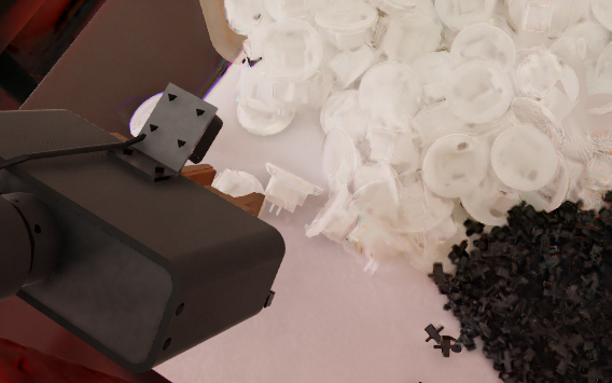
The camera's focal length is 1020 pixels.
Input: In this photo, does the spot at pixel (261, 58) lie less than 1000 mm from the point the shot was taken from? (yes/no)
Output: yes
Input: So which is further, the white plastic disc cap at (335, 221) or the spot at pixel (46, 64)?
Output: spot at pixel (46, 64)
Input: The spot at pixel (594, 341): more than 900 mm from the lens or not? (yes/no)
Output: no
